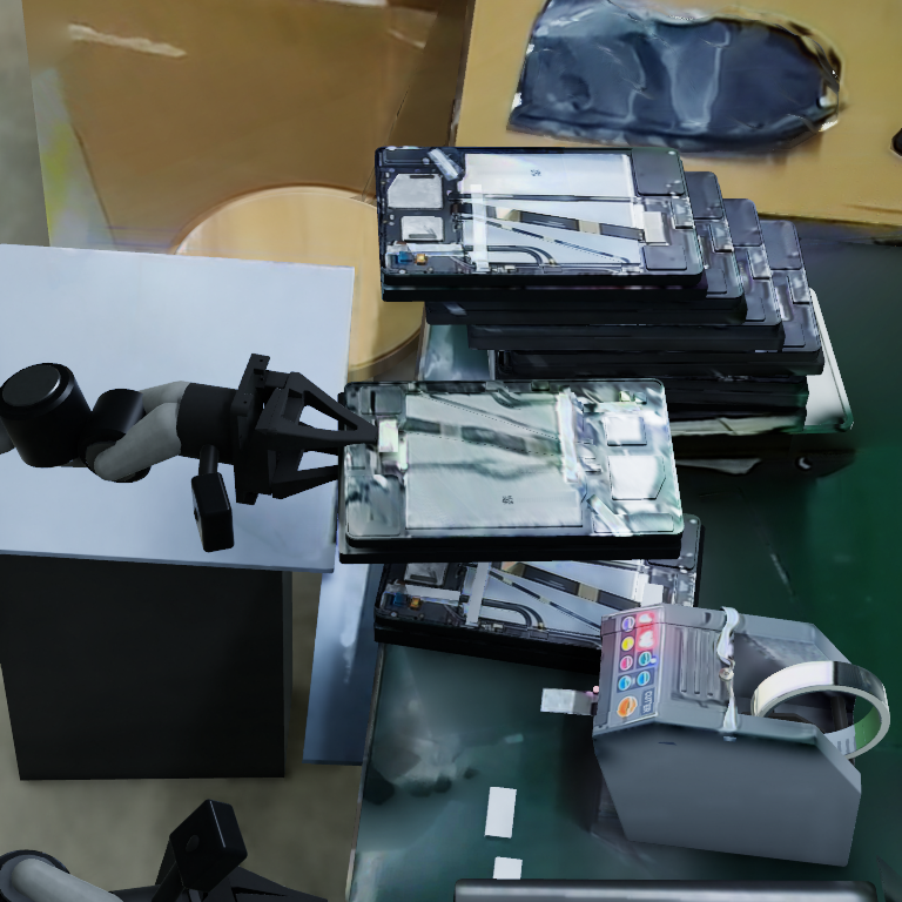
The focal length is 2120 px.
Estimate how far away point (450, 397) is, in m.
1.592
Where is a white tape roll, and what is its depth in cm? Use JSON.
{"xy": [799, 673], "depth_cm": 144.0}
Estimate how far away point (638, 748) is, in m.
1.453
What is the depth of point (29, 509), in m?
1.884
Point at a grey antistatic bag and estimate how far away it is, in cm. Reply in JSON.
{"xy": [638, 76], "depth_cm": 211.0}
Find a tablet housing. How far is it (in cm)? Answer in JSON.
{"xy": [533, 246], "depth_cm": 159.9}
